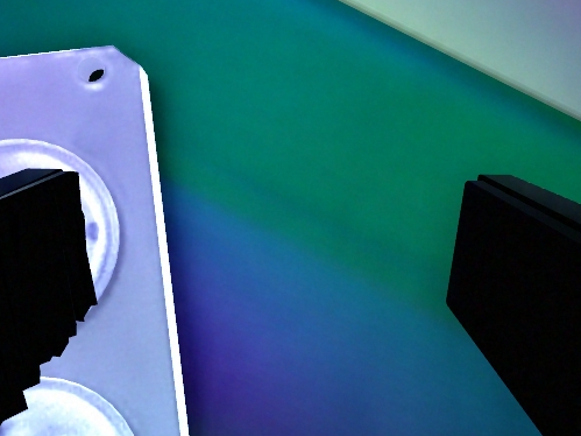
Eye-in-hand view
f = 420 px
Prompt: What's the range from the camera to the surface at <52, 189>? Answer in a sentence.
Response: Looking through the camera, the surface at <52, 189> is about 0.067 m away.

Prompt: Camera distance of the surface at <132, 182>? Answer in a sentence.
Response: In this image, the depth of the surface at <132, 182> is roughly 0.114 m.

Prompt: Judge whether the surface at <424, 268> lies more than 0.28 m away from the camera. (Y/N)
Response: N

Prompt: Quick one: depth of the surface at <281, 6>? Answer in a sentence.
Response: Seen from the camera, the surface at <281, 6> lies at a depth of 0.130 m.

